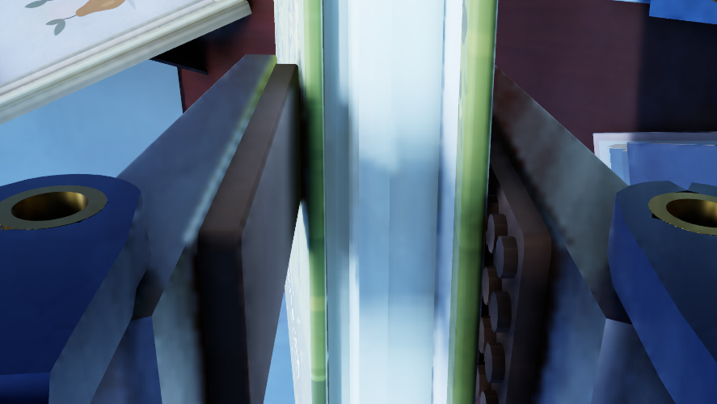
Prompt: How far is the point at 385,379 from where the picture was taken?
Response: Close to 8.0 cm.

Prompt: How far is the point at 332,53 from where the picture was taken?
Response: Looks like 8.8 cm.

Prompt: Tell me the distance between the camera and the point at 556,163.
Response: It's roughly 6.1 cm from the lens.

